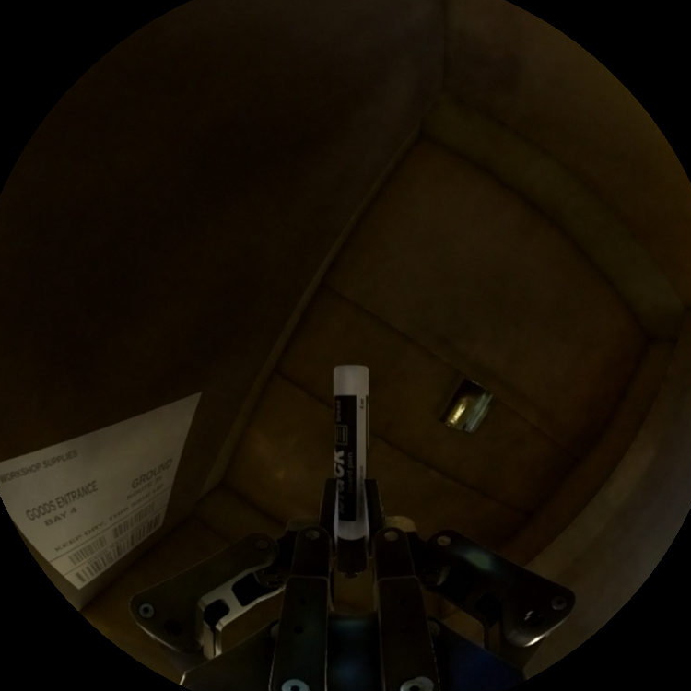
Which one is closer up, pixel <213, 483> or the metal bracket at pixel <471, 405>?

the metal bracket at pixel <471, 405>

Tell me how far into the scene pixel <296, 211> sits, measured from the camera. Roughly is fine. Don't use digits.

nine centimetres

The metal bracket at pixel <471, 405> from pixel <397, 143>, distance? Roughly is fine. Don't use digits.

twenty-one centimetres

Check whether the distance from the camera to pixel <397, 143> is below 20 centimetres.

yes

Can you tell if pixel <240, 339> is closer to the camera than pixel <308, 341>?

yes

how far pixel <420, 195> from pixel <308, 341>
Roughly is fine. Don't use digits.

seventeen centimetres

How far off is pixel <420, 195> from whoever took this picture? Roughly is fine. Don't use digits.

twenty centimetres

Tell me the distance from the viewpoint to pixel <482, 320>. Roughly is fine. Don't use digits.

twenty-one centimetres

